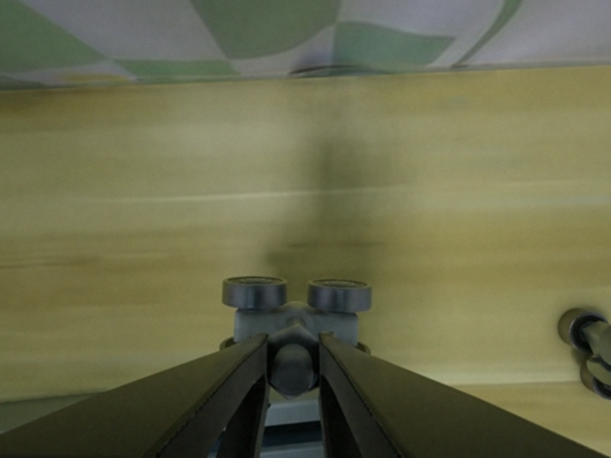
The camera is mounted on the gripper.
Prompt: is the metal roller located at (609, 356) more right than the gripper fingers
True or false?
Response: true

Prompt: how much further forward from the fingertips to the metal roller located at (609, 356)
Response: 105 millimeters from the fingertips.

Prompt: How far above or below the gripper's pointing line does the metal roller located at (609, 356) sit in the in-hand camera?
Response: Should be 68 millimeters down.

